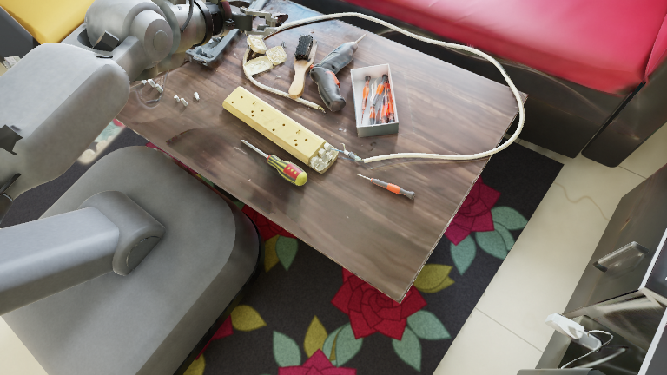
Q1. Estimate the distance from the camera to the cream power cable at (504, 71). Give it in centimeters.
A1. Roughly 84 cm from the viewpoint.

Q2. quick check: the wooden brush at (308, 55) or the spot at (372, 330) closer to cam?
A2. Looks like the wooden brush at (308, 55).

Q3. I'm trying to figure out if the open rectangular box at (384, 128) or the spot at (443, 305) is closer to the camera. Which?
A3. The open rectangular box at (384, 128).

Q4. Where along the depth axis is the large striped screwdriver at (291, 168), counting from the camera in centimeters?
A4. That's 78 cm.

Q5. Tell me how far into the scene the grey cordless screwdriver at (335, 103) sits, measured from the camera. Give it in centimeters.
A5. 84 cm or so.

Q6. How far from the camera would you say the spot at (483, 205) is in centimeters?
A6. Roughly 121 cm from the viewpoint.

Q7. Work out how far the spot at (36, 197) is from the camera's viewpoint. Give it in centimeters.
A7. That's 146 cm.

